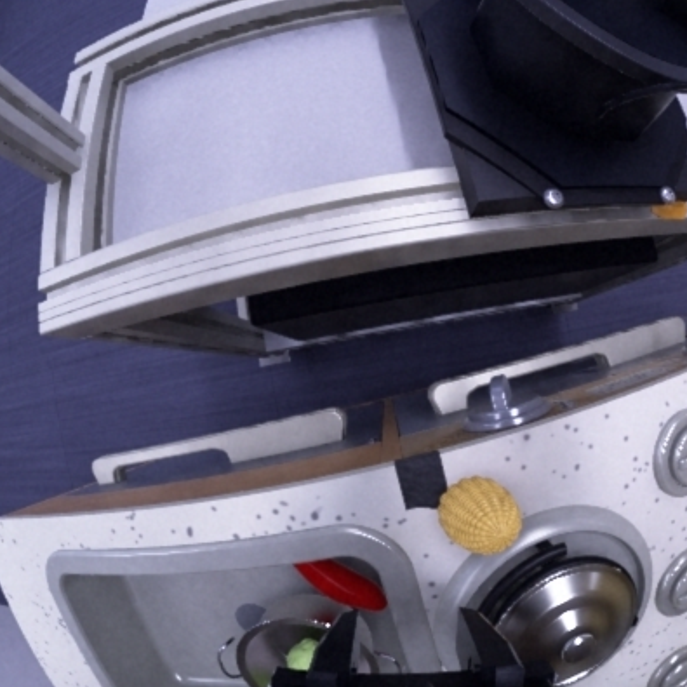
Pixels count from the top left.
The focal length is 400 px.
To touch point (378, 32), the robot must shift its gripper 1.6 centimeters left, 36.3 centimeters up and 3.1 centimeters forward.
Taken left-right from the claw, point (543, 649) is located 7.1 centimeters right.
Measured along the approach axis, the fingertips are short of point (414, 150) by 4.0 centimeters.
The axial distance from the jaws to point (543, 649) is 0.9 centimeters.
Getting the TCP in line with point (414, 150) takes 0.7 centimeters right and 25.3 centimeters up.
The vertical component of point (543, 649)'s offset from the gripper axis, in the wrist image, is 2.7 centimeters down.
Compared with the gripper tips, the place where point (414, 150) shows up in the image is higher.
